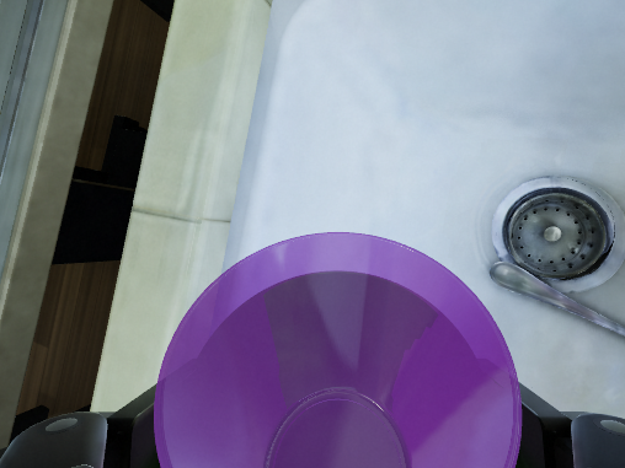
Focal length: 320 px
> Quick one: the sink drain strainer located at (x=559, y=231) or pixel (x=271, y=109), which is farther out from the camera?
sink drain strainer located at (x=559, y=231)
> camera to pixel (x=396, y=75) distance pls
Give it in mm. Leave out the unit.
279
> For this image, determine the depth of pixel (x=12, y=122). Give it in mm. Leave out the unit.
252
> So how far is pixel (x=171, y=108) from the sink drain strainer located at (x=559, y=231) in mm? Leave out the unit.
349
> Estimate the distance between the camera and pixel (x=544, y=100). Give it in mm. Leave out the unit.
260
> What distance separates pixel (x=350, y=209) from the camera in mm? Leave out the unit.
337
> Need the farther of pixel (x=490, y=274) and pixel (x=171, y=108) from the camera.
pixel (x=490, y=274)
